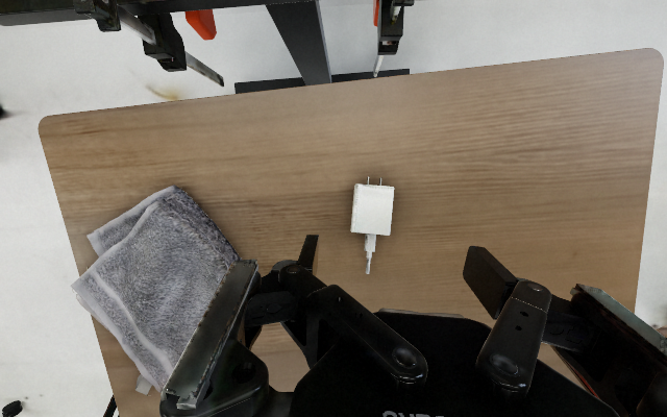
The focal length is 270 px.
Ranking the white charger @ (368, 198) and the point at (52, 247) by distance from the camera, which comes out farther?
[A] the point at (52, 247)
[B] the white charger @ (368, 198)
A
Can you tell how far the point at (9, 370) is from the camera?
[A] 119.7 cm
[B] 75.6 cm
[C] 47.8 cm
[D] 189.6 cm
A
Looking at this photo, what's the depth of the point at (496, 224)?
[A] 15.2 cm
[B] 28.6 cm
B
Measured from the camera, is the point at (109, 55) farther than the point at (32, 377)?
[A] Yes
[B] No
B
The point at (447, 323) — depth?
[A] 38.7 cm
[B] 9.1 cm
[C] 18.8 cm
B
Tell me the distance from the viewpoint to the point at (366, 388).
[A] 4.0 cm
[B] 6.8 cm
B
Between the white charger @ (368, 198) and the point at (109, 55), how far is it?
[A] 118.3 cm
[B] 76.1 cm
A
